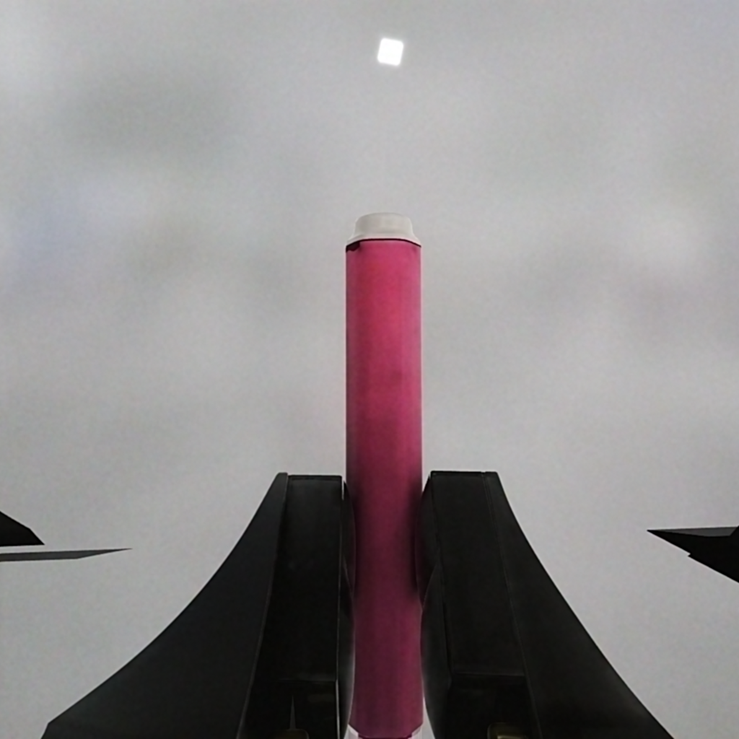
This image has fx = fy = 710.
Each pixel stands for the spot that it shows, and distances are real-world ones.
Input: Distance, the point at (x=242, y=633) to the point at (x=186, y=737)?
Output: 1.9 cm.
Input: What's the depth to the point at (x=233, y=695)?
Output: 7.6 cm.
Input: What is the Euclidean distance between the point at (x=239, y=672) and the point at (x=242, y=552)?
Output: 2.6 cm.
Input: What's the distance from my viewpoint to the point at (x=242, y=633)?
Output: 8.7 cm.
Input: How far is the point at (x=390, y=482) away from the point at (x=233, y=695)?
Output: 5.6 cm.
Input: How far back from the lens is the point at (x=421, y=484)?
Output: 13.2 cm.
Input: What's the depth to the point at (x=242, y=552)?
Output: 10.4 cm.
